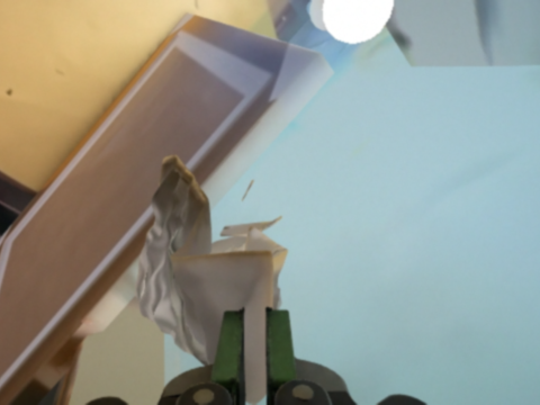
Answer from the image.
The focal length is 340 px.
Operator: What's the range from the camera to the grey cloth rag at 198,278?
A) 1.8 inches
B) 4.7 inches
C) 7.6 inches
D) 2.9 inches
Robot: B) 4.7 inches
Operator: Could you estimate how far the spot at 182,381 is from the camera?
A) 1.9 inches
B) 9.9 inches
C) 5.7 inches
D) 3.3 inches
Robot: D) 3.3 inches
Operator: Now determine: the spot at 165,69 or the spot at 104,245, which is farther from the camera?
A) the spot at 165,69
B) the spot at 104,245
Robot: A) the spot at 165,69
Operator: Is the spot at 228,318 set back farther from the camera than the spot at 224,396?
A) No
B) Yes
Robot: B) Yes
